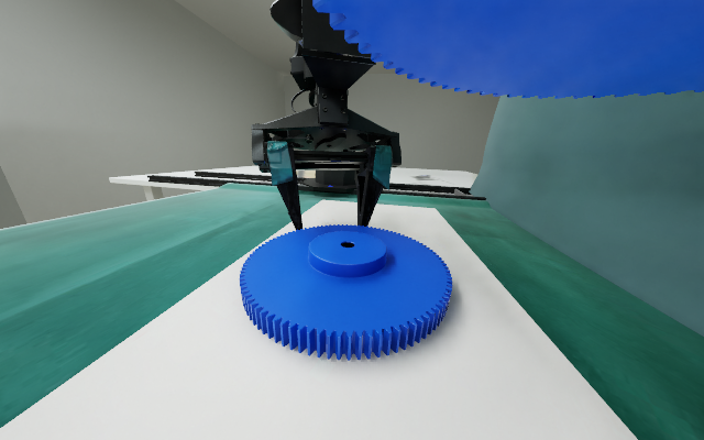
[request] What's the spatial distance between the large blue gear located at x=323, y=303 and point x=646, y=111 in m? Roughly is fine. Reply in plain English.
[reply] Roughly 0.35 m in a straight line.
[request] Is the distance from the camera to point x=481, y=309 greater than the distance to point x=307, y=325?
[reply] yes
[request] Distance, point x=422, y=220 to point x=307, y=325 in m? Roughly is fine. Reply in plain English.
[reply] Just about 0.25 m.
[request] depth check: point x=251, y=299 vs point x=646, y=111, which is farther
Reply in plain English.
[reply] Point x=646, y=111 sits farther back.
